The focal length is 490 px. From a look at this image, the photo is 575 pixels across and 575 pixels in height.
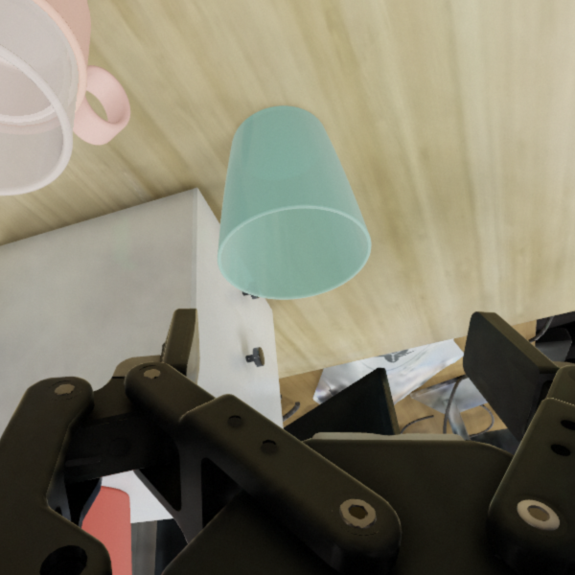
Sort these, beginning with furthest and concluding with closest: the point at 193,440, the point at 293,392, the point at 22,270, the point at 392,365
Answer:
1. the point at 293,392
2. the point at 392,365
3. the point at 22,270
4. the point at 193,440

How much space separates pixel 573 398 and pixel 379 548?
6.6cm

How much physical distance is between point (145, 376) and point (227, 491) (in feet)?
0.099

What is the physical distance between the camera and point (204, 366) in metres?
0.247

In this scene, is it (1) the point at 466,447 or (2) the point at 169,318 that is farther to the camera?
(2) the point at 169,318

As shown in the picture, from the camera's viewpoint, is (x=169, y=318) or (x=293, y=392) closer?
(x=169, y=318)

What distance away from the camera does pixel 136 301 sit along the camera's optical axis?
267 millimetres

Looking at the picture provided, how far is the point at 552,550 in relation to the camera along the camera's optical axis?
0.225 ft

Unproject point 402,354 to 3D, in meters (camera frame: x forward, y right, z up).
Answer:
(0.833, 0.187, -0.114)

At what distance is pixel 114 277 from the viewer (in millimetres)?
281

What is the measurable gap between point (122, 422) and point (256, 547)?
45 millimetres

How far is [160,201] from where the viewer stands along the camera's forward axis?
30.5 cm

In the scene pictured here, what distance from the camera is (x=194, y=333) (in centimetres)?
13.4

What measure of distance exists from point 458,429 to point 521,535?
1137 millimetres

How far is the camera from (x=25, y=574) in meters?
0.062

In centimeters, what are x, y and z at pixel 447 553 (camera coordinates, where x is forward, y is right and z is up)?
(7.4, 2.3, -3.9)

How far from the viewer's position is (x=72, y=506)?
100 millimetres
